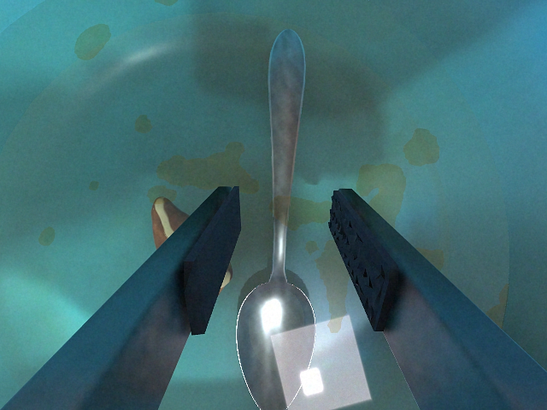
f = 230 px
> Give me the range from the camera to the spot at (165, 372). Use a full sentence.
The estimated depth of the spot at (165, 372) from the camera is 41 mm.
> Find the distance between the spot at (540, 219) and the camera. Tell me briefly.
The spot at (540, 219) sits 89 mm from the camera.
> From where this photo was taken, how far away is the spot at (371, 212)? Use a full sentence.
Judging by eye, the spot at (371, 212) is 70 mm from the camera.
